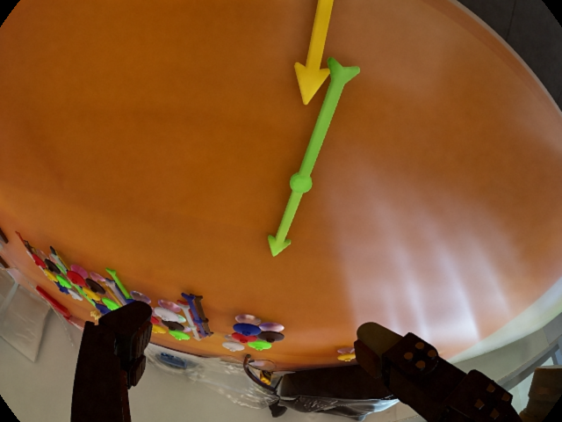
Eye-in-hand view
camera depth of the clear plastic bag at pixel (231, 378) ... 32.6 centimeters
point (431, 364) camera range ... 6.2 centimeters
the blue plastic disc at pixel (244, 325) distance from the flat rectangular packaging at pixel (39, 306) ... 63.1 centimeters
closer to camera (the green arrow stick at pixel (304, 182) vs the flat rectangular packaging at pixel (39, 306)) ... The green arrow stick
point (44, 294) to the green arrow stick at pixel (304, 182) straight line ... 53.5 centimeters
